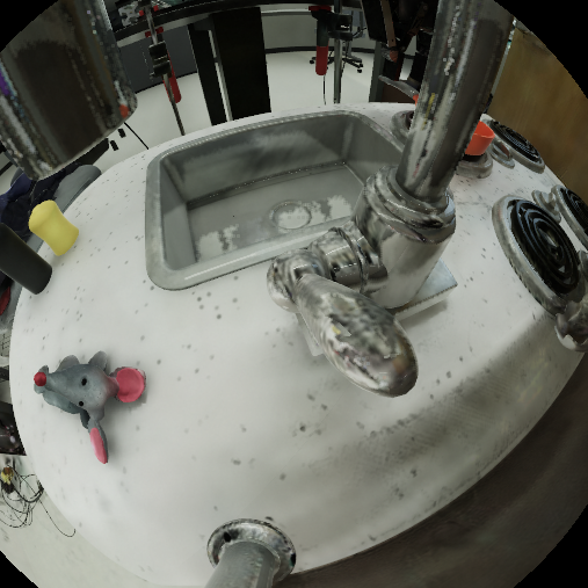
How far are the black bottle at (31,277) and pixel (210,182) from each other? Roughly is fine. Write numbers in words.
Twenty-one centimetres
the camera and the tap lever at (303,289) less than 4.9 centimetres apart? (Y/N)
N
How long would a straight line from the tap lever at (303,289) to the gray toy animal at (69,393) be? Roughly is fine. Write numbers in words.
Twelve centimetres
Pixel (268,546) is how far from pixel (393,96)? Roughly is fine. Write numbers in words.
One hundred fifty centimetres
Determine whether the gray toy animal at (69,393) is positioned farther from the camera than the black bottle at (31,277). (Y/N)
N
